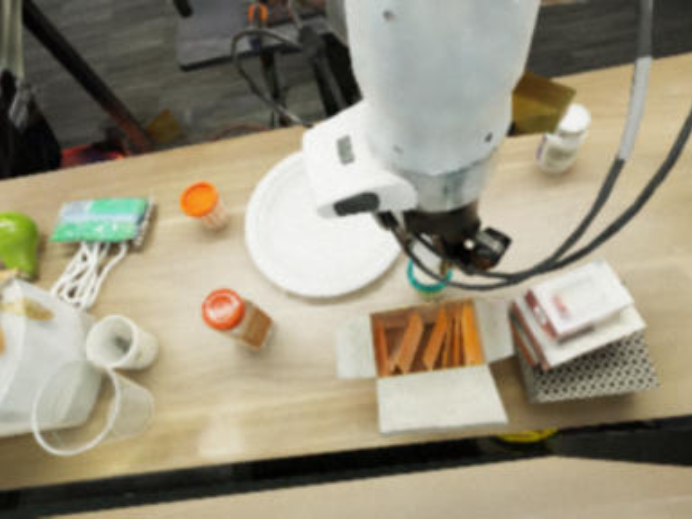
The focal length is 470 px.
<question>Please compute the straight-line distance between the spice bottle located at column 247, row 328 and the white planter appliance located at column 11, row 411. (in m) Return JSON.</question>
<answer>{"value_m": 0.238}</answer>
<question>Estimate depth: the clear plastic container located at column 76, row 411. (in m) Return JSON.</question>
<answer>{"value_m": 0.531}</answer>
<question>What distance separates the green plastic packet located at column 132, row 215 from the clear plastic container located at column 76, row 411, in m? Return JSON.</question>
<answer>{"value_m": 0.261}</answer>
<question>whats closer to the camera the white planter appliance located at column 11, row 411 or the green plastic packet located at column 132, row 215
Return JSON.</question>
<answer>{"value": "white planter appliance"}</answer>
<question>How far away does the spice bottle located at column 247, row 328 sit from the point where this was shot, in m? Return JSON.</question>
<answer>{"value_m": 0.515}</answer>
<question>Give me the range from the camera to the spot at pixel column 590, row 218. (in m) Return JSON.</question>
<answer>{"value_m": 0.236}</answer>
<question>Where along the depth axis is the spot at pixel column 262, row 341, counting from the camera, in m? Return JSON.</question>
<answer>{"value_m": 0.565}</answer>
<question>which of the spot at pixel column 343, row 249 and the spot at pixel column 554, row 321 does the camera see from farther away
Return JSON.</question>
<answer>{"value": "spot at pixel column 343, row 249"}</answer>
